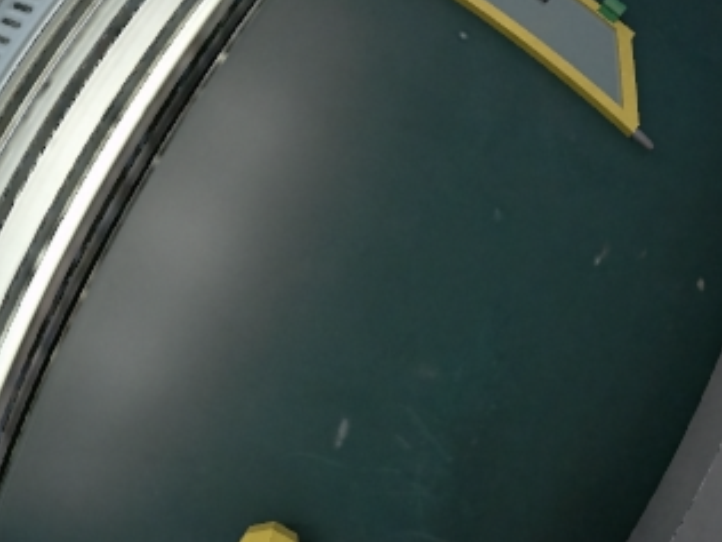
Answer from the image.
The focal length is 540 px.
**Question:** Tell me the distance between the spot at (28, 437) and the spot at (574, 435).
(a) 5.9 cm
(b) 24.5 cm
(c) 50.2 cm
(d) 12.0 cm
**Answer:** (b) 24.5 cm

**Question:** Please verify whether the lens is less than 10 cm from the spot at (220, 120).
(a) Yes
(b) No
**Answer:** (b) No

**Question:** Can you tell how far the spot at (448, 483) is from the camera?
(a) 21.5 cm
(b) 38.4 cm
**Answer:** (a) 21.5 cm

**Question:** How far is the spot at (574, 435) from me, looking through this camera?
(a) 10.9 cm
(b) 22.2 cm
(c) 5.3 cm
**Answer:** (b) 22.2 cm

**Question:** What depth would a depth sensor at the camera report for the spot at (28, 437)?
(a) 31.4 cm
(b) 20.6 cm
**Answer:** (b) 20.6 cm

